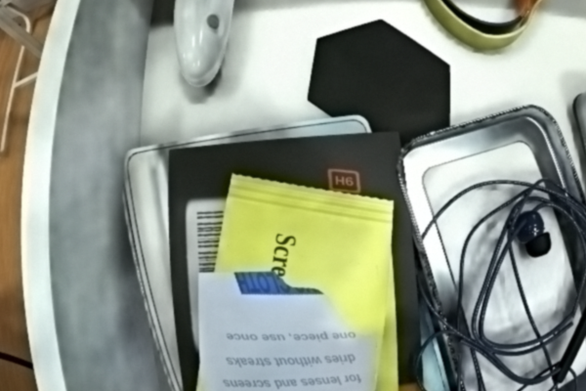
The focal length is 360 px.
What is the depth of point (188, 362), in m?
0.11
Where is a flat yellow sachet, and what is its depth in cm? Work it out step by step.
Pixel: (343, 244)
Opposite edges: (214, 265), (387, 295)
Size in pixels = √((387 − 214)² + (295 − 265)²) = 176 px
Real size ≈ 5.9 cm
Depth = focal length × real size ÷ size in pixels = 360 × 5.9 ÷ 176 = 12.1 cm
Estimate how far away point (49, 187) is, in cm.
8.3
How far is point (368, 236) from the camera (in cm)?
12.1
